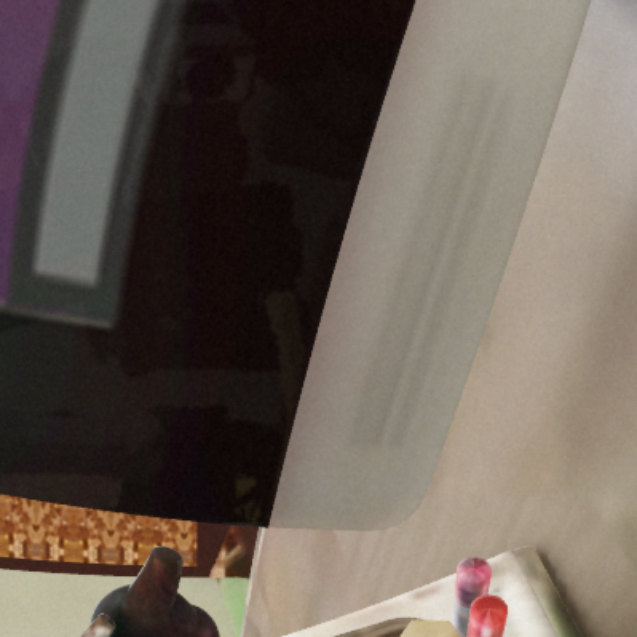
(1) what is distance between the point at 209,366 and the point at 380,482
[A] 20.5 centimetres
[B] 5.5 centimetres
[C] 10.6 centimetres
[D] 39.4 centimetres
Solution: [B]
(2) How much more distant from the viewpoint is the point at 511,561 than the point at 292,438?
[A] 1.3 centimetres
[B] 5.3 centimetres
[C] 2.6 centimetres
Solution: [B]
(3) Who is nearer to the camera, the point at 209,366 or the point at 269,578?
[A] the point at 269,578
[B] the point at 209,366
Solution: [B]
